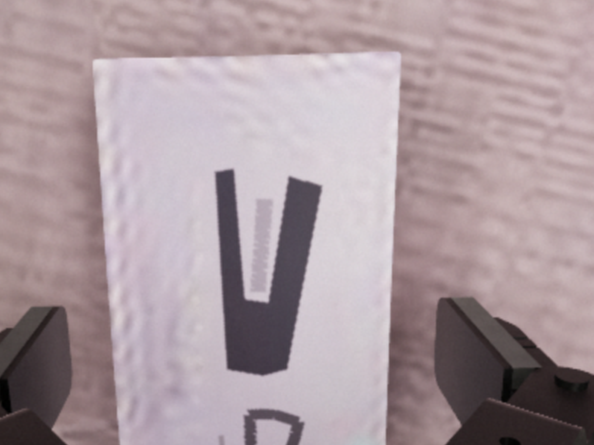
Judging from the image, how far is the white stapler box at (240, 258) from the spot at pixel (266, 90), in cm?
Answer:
Just about 3.6 centimetres.
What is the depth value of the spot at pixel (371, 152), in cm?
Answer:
The spot at pixel (371, 152) sits about 13.3 centimetres away.
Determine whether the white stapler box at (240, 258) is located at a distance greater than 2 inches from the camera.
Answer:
Yep.
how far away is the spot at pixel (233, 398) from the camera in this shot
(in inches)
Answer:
Depth: 5.7 inches.
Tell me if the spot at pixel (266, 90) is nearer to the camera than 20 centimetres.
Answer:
Yep.
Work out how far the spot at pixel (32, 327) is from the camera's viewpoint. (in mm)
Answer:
Close to 127 millimetres.
